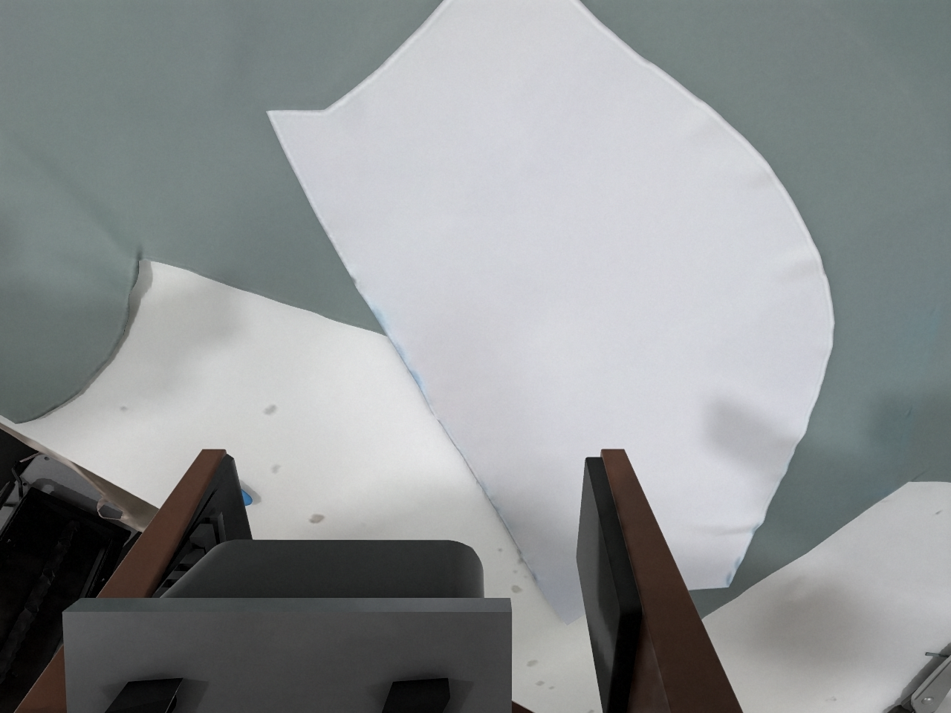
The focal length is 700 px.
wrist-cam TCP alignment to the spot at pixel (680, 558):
13.3 cm to the right, then 21.3 cm down.
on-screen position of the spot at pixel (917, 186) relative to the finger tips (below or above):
Above.
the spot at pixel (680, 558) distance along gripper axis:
20.3 cm.
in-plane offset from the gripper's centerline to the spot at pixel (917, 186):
19.7 cm to the right, then 1.2 cm up.
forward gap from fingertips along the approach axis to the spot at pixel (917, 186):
18.9 cm.
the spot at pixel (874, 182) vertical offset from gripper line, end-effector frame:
1.4 cm up.
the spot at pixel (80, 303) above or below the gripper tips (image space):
Above.
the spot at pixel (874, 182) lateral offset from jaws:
17.7 cm to the right.
